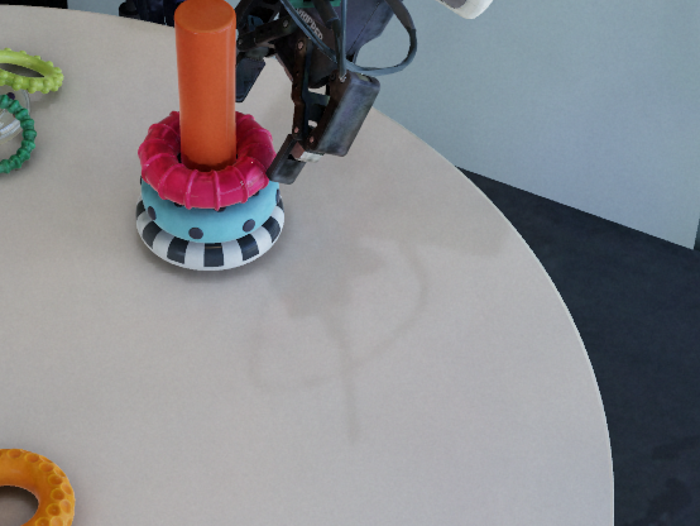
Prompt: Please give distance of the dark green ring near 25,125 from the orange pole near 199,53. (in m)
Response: 0.23 metres

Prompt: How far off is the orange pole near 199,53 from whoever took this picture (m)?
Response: 1.34 metres

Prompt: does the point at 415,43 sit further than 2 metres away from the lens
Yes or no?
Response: no

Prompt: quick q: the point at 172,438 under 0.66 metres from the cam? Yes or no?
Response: no

